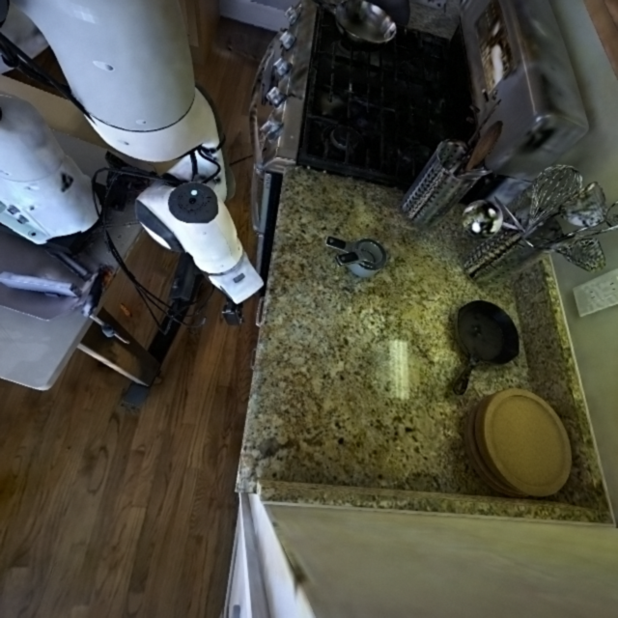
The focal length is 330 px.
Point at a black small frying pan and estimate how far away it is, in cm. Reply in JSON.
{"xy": [486, 331], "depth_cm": 78.6}
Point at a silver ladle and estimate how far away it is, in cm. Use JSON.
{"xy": [480, 217], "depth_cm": 63.1}
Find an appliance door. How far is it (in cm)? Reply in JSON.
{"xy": [266, 205], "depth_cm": 102.0}
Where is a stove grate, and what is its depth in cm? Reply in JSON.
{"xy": [309, 159], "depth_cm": 85.6}
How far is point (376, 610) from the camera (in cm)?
16.9
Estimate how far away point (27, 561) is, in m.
1.146
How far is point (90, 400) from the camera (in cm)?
136.7
